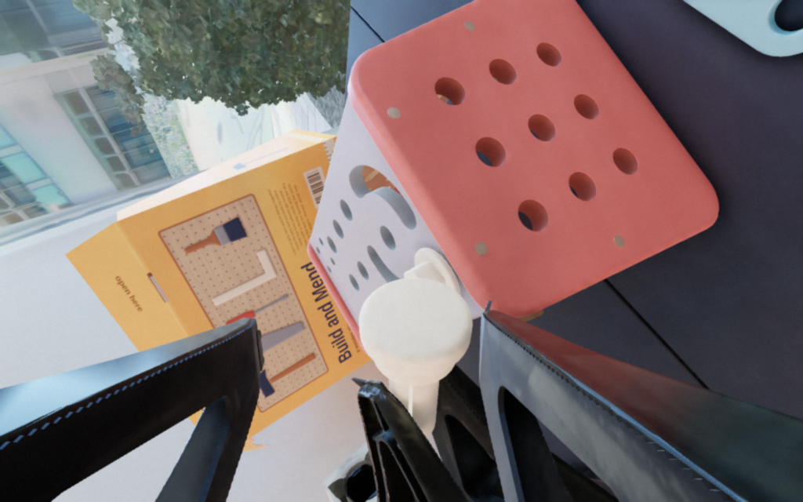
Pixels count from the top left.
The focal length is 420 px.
The horizontal and vertical correction to target point column 424, row 144 is 2 centimeters right and 3 centimeters up.
Along where the gripper points, the separation between its tips and point column 794, row 394 is 11 centimeters.
To point right at point column 794, row 394, I need to shift 23 centimeters right and 11 centimeters down.
Relative to my fingers, point column 769, row 351 is on my right.
To point right at point column 769, row 351, the image-frame shift for the gripper is down.
Looking down the gripper's axis, the fingertips are behind point column 769, row 351 by 12 centimeters.
In the gripper's forward direction, the gap from the tips to point column 424, row 144 measures 11 centimeters.
